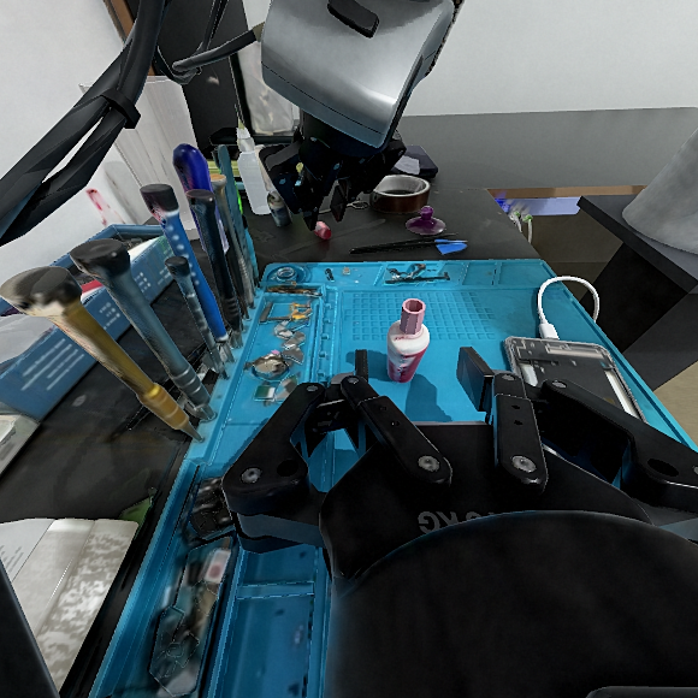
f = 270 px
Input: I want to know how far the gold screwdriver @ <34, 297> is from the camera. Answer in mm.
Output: Roughly 75mm
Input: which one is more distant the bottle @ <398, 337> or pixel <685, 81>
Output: Pixel <685, 81>
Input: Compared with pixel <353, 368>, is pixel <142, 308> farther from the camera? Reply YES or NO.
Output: NO
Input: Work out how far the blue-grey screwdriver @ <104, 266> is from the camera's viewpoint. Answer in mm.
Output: Roughly 93mm
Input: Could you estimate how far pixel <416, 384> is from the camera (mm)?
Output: Roughly 195mm
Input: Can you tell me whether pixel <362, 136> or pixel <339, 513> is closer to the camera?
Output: Pixel <339, 513>
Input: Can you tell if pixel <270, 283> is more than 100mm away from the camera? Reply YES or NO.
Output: YES
